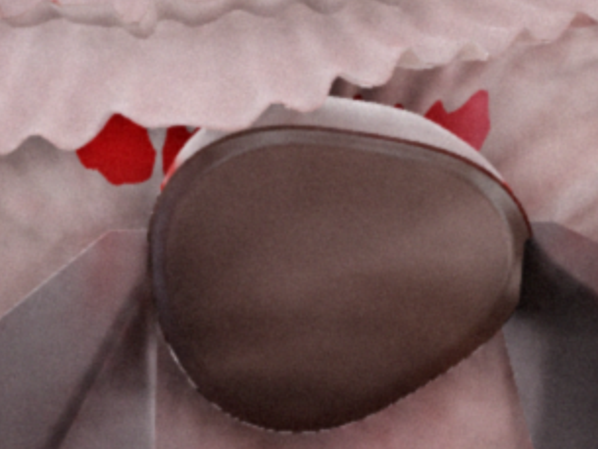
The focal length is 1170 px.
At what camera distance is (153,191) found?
0.404ft

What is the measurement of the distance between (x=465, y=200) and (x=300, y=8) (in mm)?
24

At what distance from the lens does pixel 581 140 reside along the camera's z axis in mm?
128

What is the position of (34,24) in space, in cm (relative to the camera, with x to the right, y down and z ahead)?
(-2.4, -1.8, 10.5)

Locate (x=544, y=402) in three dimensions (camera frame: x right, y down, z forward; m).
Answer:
(0.020, 0.015, 0.099)

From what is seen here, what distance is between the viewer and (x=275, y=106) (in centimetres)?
10.2

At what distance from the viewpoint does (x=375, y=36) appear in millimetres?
106

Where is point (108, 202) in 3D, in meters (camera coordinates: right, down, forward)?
(-0.020, -0.002, 0.122)

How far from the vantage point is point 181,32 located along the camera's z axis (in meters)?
0.11

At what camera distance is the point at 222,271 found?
0.340 ft

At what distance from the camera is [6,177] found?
11.7cm

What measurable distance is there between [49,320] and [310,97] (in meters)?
0.03

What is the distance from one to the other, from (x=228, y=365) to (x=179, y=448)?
0.02 meters

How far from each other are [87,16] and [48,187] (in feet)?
0.07

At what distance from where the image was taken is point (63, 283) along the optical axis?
90mm

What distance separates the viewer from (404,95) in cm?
12.6

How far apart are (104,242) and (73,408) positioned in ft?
0.11
